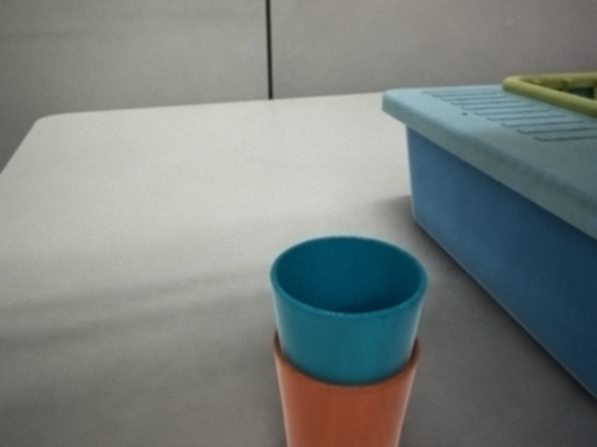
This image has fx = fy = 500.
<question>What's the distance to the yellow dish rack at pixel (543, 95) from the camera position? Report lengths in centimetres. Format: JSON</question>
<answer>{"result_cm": 29.5}</answer>
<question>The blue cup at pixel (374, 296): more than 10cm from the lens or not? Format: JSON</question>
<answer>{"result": true}</answer>
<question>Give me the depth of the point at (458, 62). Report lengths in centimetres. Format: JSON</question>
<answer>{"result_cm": 83.0}</answer>
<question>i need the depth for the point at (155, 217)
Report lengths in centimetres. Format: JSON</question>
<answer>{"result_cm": 35.9}</answer>
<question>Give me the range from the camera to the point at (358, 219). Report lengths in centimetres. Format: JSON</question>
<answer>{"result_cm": 35.4}</answer>
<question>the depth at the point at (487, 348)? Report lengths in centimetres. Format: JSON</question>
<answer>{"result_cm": 22.5}</answer>
